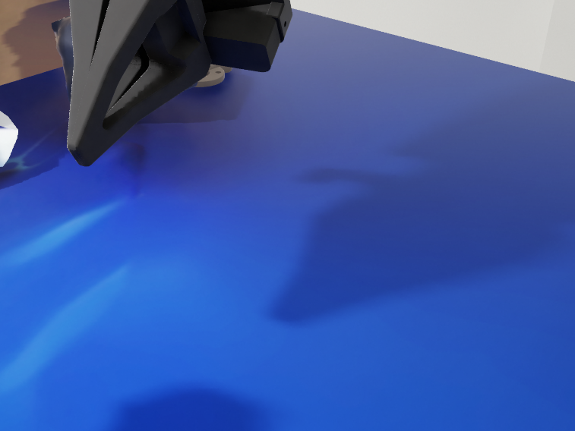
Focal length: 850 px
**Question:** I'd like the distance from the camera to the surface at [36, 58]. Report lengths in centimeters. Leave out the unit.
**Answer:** 66.5

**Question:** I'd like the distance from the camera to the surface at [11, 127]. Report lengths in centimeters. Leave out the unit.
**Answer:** 47.3

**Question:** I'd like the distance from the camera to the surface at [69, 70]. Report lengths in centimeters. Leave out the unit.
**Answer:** 53.6

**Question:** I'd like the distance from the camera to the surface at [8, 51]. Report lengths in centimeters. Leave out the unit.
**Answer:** 64.3

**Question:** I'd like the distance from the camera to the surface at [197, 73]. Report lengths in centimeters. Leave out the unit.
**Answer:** 35.9

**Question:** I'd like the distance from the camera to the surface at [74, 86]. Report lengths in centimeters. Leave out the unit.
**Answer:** 31.3

